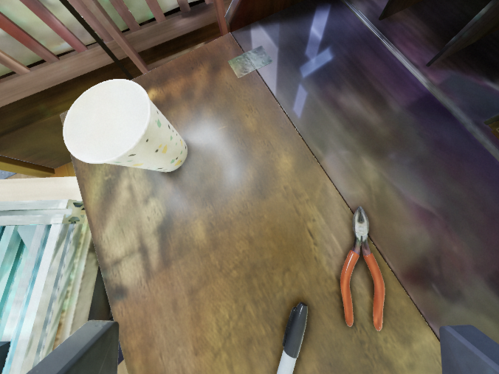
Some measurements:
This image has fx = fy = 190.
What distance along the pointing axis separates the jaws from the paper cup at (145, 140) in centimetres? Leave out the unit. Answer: 11.8
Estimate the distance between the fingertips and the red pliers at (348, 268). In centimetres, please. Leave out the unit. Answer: 20.4
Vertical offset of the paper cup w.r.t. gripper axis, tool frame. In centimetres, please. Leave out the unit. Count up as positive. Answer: +8.2
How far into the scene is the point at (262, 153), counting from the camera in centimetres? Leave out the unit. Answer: 28.2
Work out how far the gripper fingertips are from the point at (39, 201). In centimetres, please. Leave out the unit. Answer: 42.7
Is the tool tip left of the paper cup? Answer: No
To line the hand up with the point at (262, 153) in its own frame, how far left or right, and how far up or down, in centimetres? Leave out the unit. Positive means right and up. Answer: (-0.4, +8.0)
